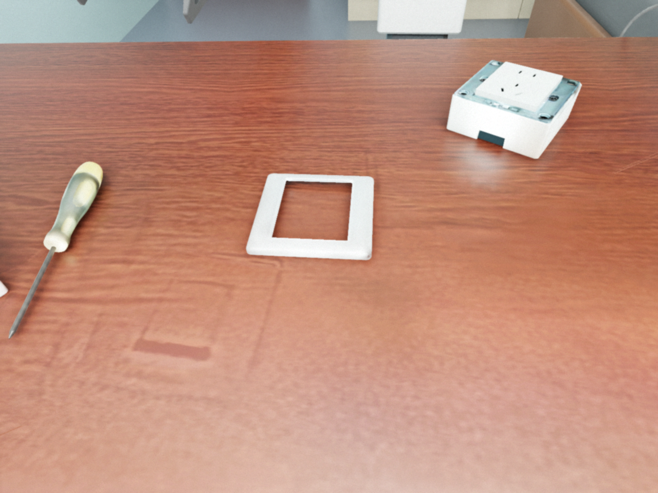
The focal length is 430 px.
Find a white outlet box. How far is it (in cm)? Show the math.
Pixel: (518, 120)
Edges: (460, 87), (564, 122)
Size in pixels = √((564 − 460)² + (122 − 87)²) = 110 px
True size ≈ 9.8 cm
Distance from the camera = focal length × true size / size in pixels = 430 × 9.8 / 110 = 38.3 cm
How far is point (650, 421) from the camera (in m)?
0.216
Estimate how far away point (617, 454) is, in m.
0.206
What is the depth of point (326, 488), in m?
0.200
